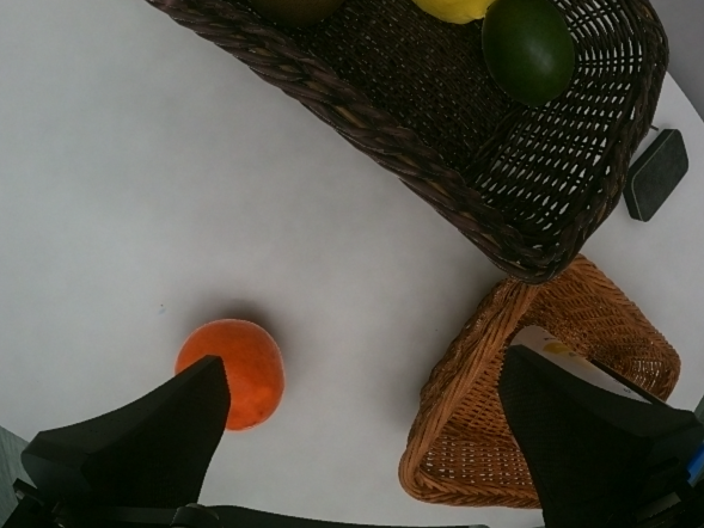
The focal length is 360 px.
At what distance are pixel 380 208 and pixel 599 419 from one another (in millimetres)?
191

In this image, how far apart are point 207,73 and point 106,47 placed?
0.080m

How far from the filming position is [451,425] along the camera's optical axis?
0.275m

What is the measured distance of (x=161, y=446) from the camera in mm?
74

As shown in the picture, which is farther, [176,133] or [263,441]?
[263,441]

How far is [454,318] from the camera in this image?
0.880ft

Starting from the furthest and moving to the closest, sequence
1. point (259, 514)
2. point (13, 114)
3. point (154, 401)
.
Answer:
point (259, 514) > point (13, 114) > point (154, 401)

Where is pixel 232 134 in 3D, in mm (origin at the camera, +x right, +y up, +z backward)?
(-74, 80, -207)

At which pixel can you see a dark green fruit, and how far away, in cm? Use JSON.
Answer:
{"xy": [520, 40], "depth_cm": 15.6}

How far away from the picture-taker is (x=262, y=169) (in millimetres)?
216

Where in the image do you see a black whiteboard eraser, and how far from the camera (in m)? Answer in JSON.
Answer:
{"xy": [650, 175], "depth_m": 0.248}

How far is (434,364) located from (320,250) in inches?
5.13

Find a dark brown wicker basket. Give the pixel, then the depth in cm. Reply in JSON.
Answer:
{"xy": [185, 1], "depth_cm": 9.7}

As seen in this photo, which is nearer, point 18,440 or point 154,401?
point 154,401

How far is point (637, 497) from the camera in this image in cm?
4.7

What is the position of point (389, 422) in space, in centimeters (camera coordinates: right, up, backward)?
(3.1, -13.3, -28.6)

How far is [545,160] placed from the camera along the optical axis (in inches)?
7.32

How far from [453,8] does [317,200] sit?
5.67 inches

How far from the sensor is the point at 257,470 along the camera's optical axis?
280 mm

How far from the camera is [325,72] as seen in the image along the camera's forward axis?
0.116 m
